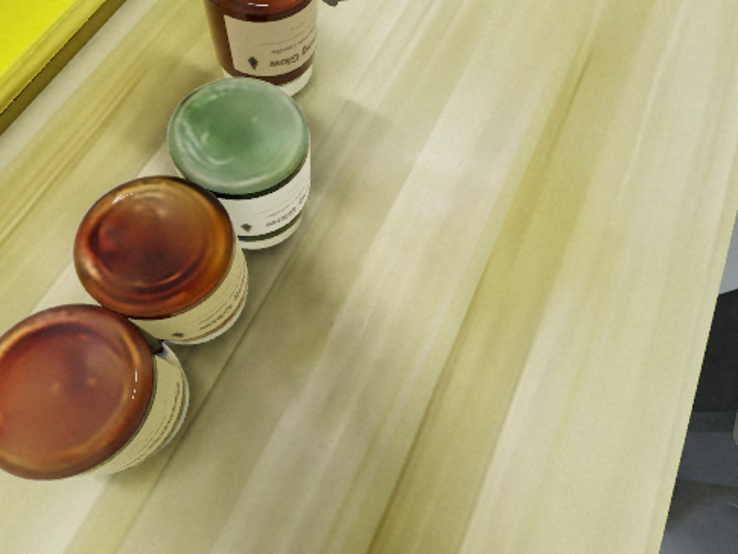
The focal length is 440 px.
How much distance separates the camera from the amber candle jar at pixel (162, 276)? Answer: 16.4 cm.
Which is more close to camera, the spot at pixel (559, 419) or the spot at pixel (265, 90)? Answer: The spot at pixel (265, 90).
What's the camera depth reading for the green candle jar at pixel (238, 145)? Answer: 18.9 cm.
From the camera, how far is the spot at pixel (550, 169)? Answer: 28.5 cm.
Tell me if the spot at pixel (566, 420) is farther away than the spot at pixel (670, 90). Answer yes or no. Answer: No.
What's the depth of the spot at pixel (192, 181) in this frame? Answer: 18.1 cm.
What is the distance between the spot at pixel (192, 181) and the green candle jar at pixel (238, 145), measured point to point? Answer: 2.6 cm.
